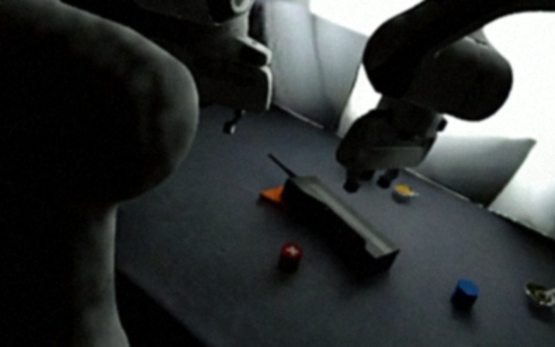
Which object lies further away from the lens, point <113, 93> or the black handheld electronics at <368, 256>? Format: JSON
=> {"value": "black handheld electronics at <368, 256>"}
What's the camera depth reading for point <165, 172> in meters? Format: JSON
=> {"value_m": 0.261}
What's the depth of point <498, 304> in this frame in meters? Format: JSON
=> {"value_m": 0.672}
